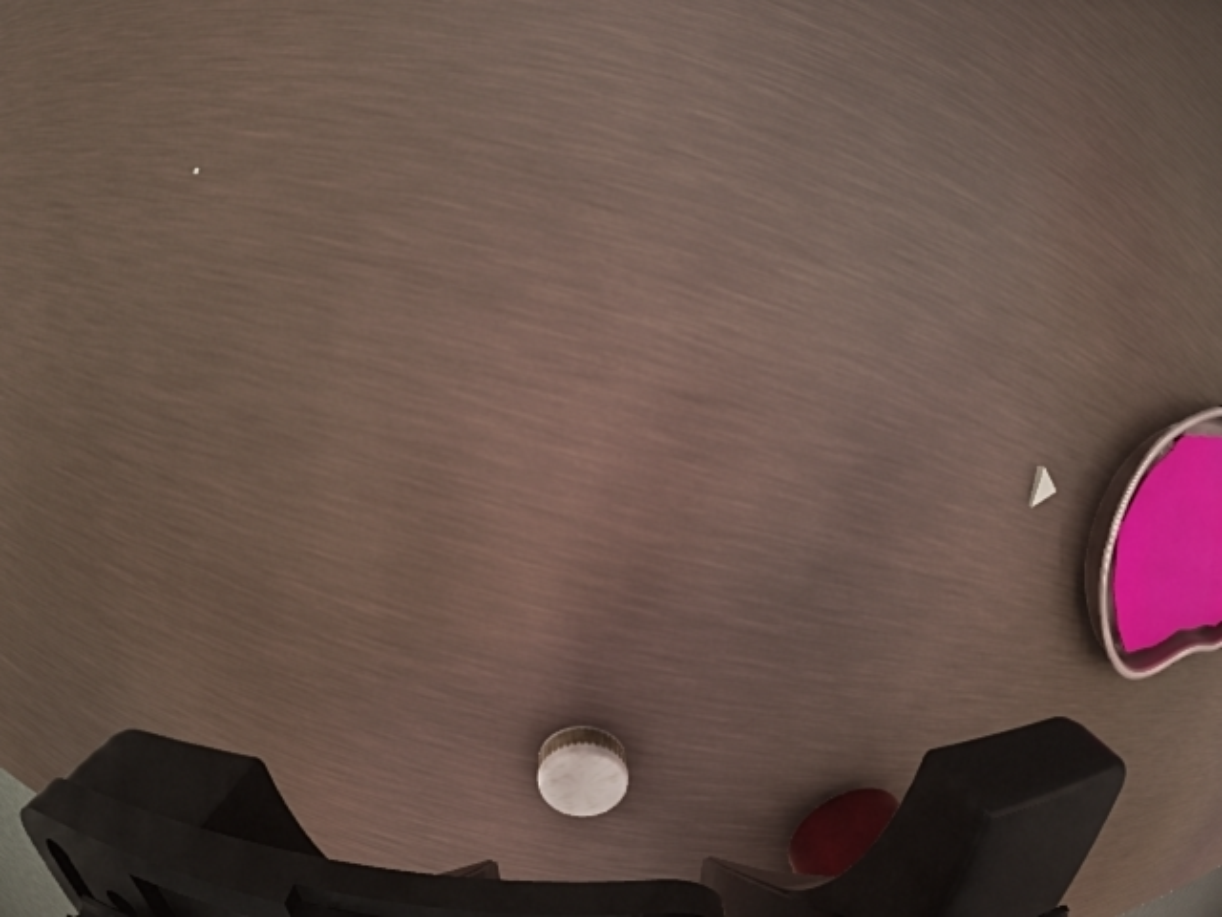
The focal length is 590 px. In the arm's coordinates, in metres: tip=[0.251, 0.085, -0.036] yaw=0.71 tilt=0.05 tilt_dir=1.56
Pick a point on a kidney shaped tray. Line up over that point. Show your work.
Kidney shaped tray: at (1100, 549)
Spot straight below the gripper: (593, 772)
Offset right in the image ~ 0.202 m
Offset up in the image ~ 0.061 m
Image right, in the arm's axes = (cos(yaw), sin(yaw)) = (cos(0.71), sin(0.71)) = (0.758, 0.652)
Image up, in the arm's axes = (-sin(yaw), cos(yaw)) = (-0.652, 0.758)
Move = offset right * image right + offset up * image up = 0.202 * (0.758, 0.652) + 0.061 * (-0.652, 0.758) = (0.113, 0.178) m
New position = tip + move = (0.251, 0.085) + (0.113, 0.178) = (0.364, 0.263) m
Length of the move = sqrt(0.113**2 + 0.178**2) = 0.211 m
Already lined up (within 0.02 m)? 0.211 >= 0.02, so no
